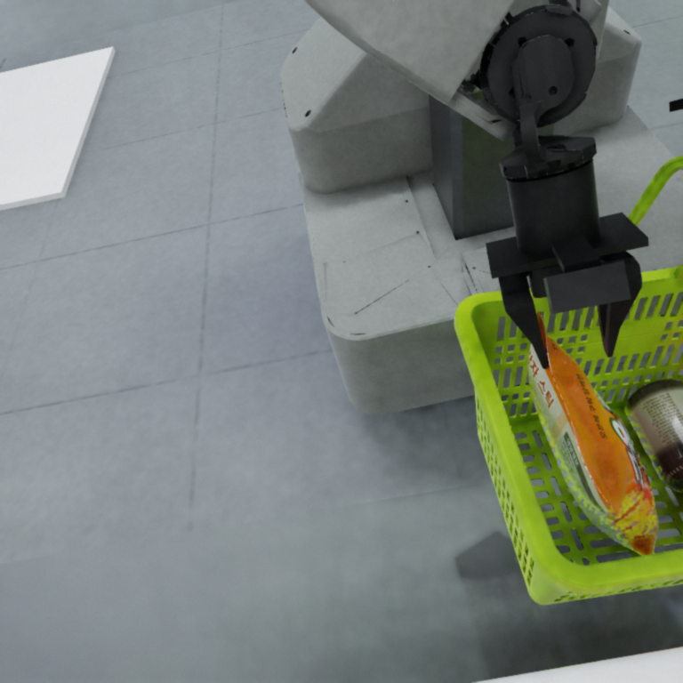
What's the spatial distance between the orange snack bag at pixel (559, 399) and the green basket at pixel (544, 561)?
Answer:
I get 0.4 ft.
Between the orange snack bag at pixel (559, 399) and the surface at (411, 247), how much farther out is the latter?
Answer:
The gap is 1.0 ft.
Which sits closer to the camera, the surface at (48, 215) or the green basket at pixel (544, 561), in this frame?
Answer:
The green basket at pixel (544, 561) is closer.
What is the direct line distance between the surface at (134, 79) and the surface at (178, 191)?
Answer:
roughly 2.1 ft
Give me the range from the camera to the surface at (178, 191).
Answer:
Somewhere near 4.3 ft.
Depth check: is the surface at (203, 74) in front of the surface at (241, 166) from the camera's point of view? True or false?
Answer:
false
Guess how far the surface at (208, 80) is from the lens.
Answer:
Approximately 5.3 ft.
